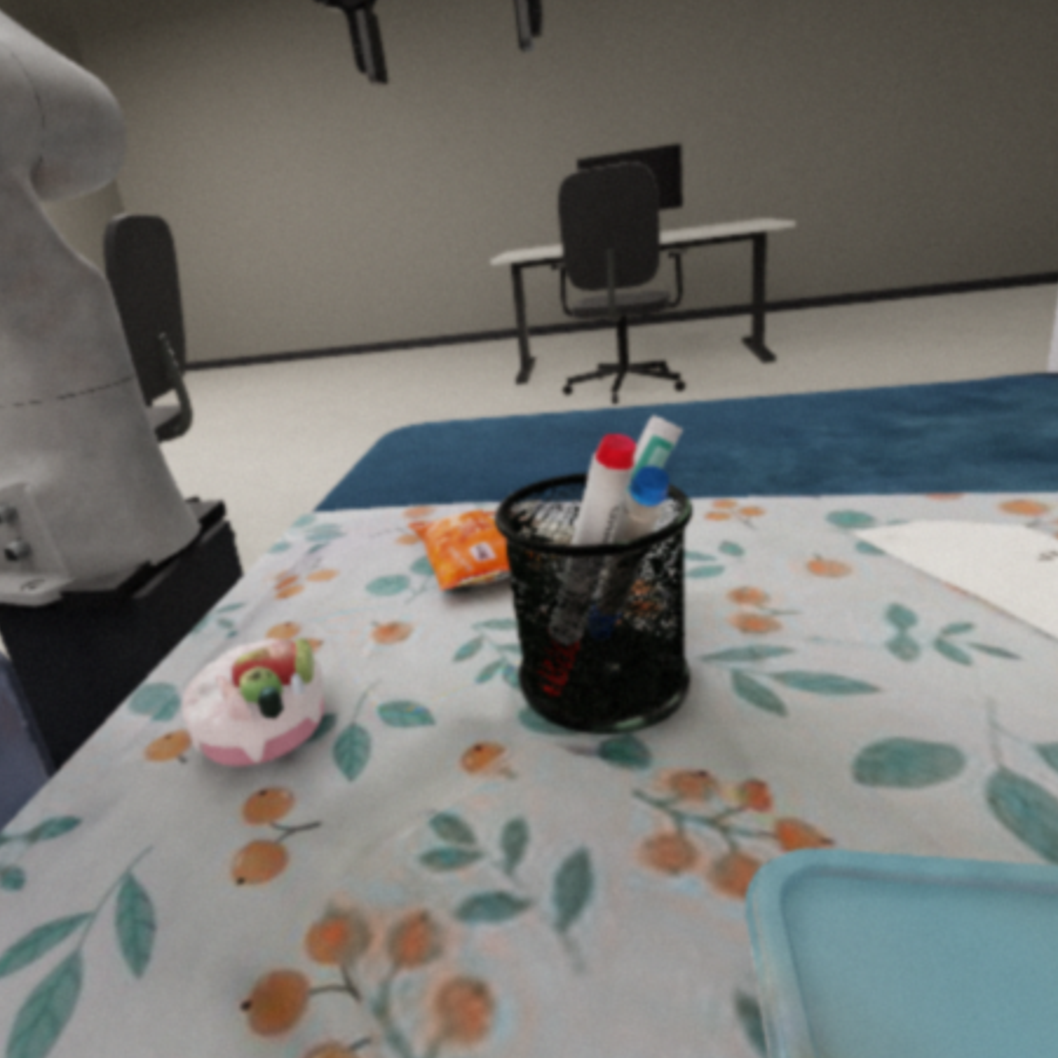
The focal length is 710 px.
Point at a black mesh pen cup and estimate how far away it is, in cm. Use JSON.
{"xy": [625, 669], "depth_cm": 31.5}
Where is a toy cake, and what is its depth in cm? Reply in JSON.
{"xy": [256, 709], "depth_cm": 33.0}
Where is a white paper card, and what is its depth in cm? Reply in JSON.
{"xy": [1012, 554], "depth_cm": 41.9}
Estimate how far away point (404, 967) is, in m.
0.236
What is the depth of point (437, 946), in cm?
24.1
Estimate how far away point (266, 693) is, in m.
0.322
